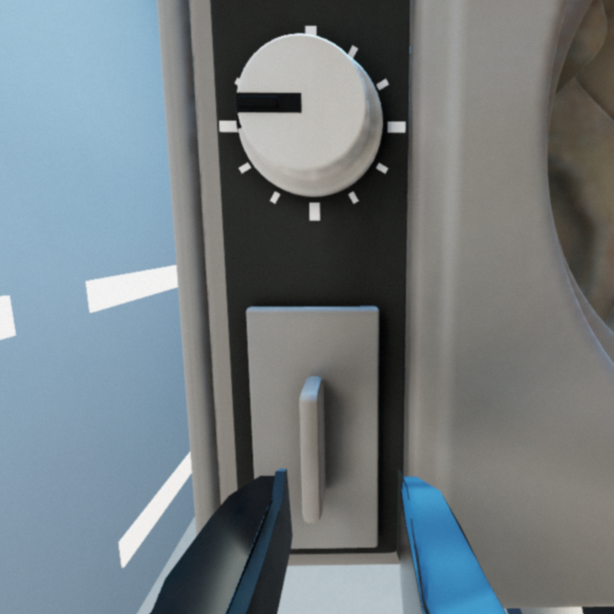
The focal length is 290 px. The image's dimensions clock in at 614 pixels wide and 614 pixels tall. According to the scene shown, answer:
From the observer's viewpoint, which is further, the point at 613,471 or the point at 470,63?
the point at 613,471

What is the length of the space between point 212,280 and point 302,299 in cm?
3.7

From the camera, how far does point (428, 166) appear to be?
0.292ft

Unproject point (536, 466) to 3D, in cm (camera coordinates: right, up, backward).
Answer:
(8.4, -5.6, -9.6)

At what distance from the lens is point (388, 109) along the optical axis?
0.289 ft

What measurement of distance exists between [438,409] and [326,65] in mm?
118

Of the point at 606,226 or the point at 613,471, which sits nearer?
the point at 613,471

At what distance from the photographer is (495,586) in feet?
0.369

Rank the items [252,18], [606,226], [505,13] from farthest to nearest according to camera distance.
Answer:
[606,226]
[252,18]
[505,13]

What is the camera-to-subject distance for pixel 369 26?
0.270ft

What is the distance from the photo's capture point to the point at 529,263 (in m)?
0.078

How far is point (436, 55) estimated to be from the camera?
0.248 ft

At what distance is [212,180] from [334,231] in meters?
0.050

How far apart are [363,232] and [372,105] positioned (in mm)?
43

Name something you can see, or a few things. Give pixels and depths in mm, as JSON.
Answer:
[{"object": "white washing machine dial", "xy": [290, 121], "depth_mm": 80}, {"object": "grey washing machine soap drawer", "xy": [334, 469], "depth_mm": 125}]

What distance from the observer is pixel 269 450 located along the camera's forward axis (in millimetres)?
128

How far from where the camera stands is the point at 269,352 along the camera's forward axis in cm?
11.7

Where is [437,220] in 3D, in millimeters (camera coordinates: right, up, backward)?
(46, 31, -87)
